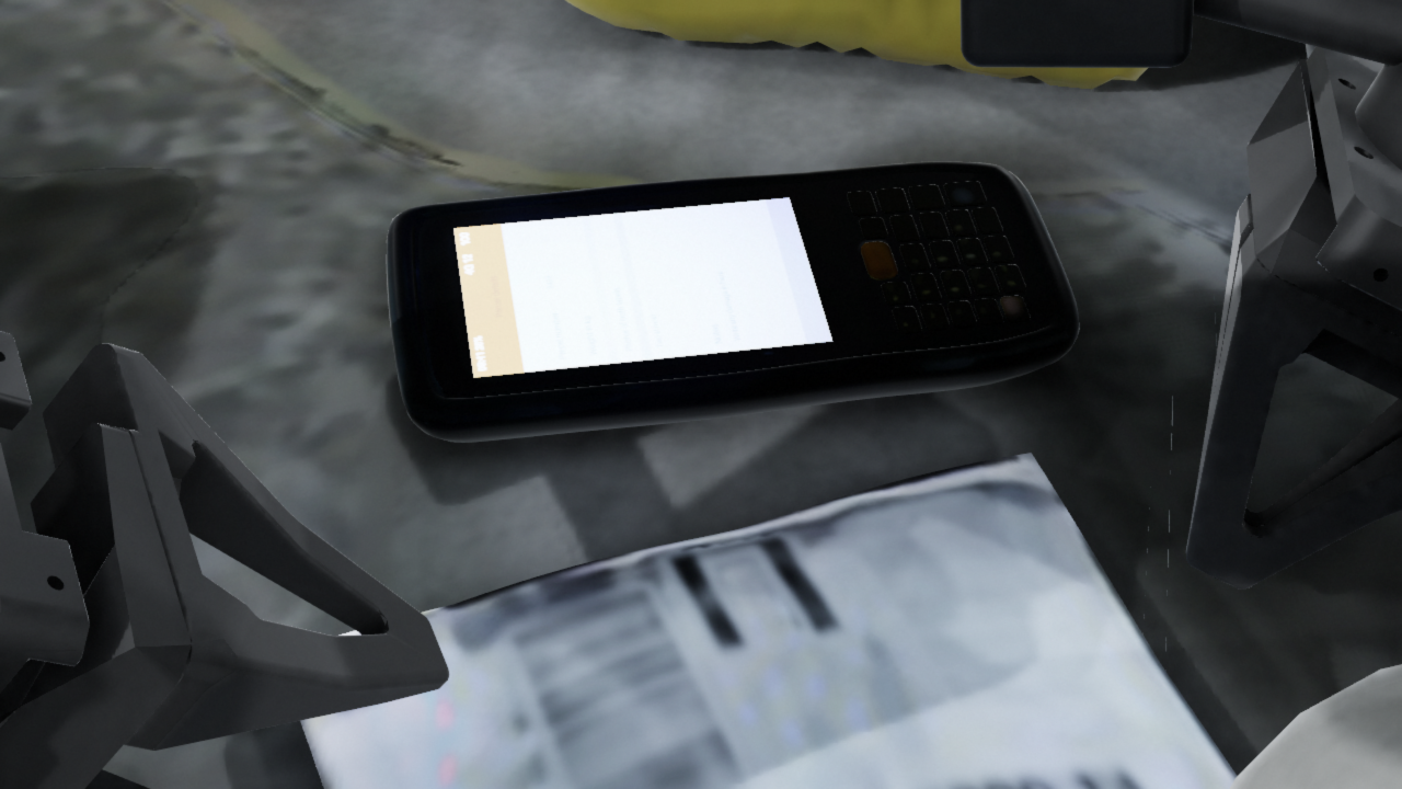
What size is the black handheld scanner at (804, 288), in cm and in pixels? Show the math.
Real size ≈ 16.7 cm
Opposite edges: (391, 329), (1061, 263)
Size in pixels = √((1061 − 391)² + (329 − 263)²) = 673 px
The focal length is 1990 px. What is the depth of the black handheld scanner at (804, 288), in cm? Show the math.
Depth = focal length × real size / size in pixels = 1990 × 16.7 / 673 = 49.4 cm
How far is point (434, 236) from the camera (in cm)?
49.9
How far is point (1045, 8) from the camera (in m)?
0.361
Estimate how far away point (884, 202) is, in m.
0.513
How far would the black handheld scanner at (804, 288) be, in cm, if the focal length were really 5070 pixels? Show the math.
Depth = focal length × real size / size in pixels = 5070 × 16.7 / 673 = 125.8 cm
